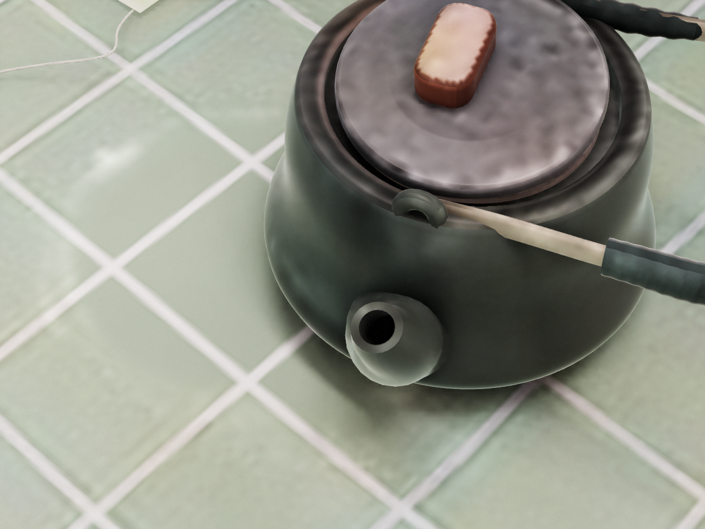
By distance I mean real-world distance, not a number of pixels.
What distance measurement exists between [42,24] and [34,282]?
94 millimetres

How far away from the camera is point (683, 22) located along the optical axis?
0.342m

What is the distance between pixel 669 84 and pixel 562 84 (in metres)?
0.110

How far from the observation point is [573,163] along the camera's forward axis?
12.76 inches

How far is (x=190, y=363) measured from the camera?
36.5 centimetres

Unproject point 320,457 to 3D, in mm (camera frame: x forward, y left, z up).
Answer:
(350, 7, -45)

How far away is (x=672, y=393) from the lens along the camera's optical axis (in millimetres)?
361

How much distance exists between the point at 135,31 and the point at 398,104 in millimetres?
137

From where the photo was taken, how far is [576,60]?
32.8 centimetres

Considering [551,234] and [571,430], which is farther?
[571,430]

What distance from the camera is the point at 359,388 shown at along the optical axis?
36.1cm

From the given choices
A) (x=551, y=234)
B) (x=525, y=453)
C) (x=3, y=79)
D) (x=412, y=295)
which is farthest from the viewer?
(x=3, y=79)

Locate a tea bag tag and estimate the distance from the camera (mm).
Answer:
(131, 3), 440 mm

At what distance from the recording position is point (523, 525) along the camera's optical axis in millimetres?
339

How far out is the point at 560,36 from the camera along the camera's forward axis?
332mm

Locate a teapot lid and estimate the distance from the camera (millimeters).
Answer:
(444, 120), 322 millimeters

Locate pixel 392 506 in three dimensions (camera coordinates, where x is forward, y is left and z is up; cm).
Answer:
(34.2, -0.9, -5.5)

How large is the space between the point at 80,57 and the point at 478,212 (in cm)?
16.6

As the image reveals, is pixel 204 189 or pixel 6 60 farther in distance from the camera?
pixel 6 60
